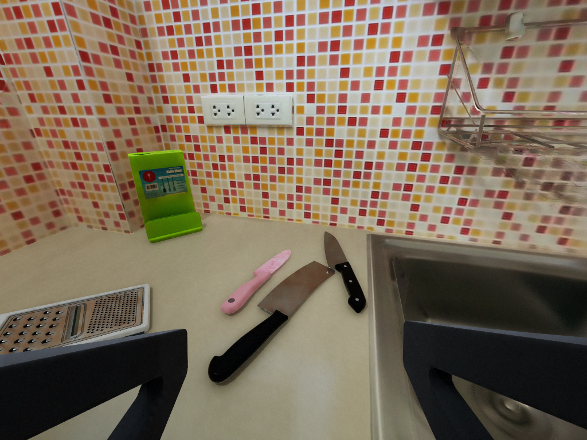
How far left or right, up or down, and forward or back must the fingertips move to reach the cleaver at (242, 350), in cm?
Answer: Looks like 6.6 cm to the left, 14.0 cm down and 23.7 cm forward.
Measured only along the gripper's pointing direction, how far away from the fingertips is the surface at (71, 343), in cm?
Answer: 25.1 cm ahead.
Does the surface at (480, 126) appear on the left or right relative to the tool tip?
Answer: Confirmed: right.
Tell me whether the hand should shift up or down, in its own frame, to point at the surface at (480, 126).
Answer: In gripper coordinates, pointing straight at the surface at (480, 126) requires the gripper to move up.
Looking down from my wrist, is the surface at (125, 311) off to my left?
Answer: yes
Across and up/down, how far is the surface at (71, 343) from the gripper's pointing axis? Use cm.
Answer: To center the surface at (71, 343) on the tool axis, the gripper moves 30.1 cm to the left and 13.9 cm down.
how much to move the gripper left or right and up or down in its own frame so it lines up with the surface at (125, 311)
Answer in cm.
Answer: The sideways and vertical offset from the gripper's axis to the surface at (125, 311) is 26.7 cm to the left and 11.9 cm down.
